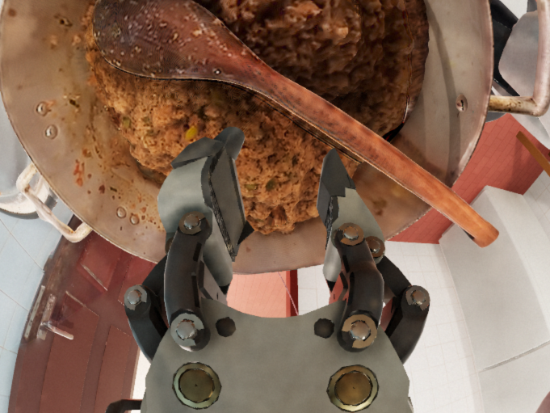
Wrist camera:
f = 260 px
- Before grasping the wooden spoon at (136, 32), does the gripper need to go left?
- yes
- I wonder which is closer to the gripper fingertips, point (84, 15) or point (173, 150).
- point (173, 150)
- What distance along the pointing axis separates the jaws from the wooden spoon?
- 6.0 cm
